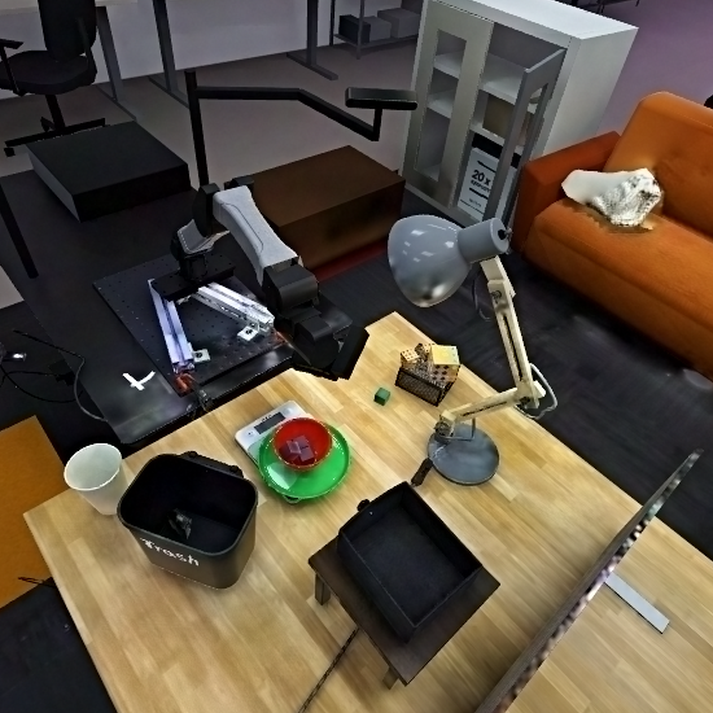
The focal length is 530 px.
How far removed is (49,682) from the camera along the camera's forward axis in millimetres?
1392

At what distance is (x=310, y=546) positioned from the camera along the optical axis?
945mm

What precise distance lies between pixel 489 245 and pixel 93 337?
3.068 ft

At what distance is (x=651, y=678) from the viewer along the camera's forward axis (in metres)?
0.84

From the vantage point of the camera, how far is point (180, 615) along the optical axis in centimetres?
85.3

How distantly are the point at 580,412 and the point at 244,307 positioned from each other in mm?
1507

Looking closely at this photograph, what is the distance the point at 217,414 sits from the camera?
1.12m

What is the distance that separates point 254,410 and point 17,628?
98.8 cm

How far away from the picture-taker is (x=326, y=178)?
103.86 inches

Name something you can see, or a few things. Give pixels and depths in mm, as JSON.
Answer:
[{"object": "small dark wooden stand", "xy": [454, 616], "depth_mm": 744}, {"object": "lamp", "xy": [438, 267], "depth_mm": 813}, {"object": "white cup", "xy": [86, 469], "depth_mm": 934}, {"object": "crumpled white cloth", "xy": [612, 197], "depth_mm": 2379}, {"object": "black trash bin", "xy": [208, 546], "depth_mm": 925}, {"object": "black box", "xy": [409, 536], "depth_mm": 805}]

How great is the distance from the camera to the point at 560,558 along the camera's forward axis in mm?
966

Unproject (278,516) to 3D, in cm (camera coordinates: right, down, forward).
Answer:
(-14.2, 29.0, 97.8)

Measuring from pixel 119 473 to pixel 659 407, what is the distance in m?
2.11

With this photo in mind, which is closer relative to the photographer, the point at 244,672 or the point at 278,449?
the point at 244,672

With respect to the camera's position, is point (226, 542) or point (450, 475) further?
point (450, 475)

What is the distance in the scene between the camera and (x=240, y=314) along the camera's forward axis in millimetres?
1274

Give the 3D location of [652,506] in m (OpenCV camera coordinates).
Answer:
(0.402, 0.203, 0.722)

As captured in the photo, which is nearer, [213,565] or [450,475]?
[213,565]
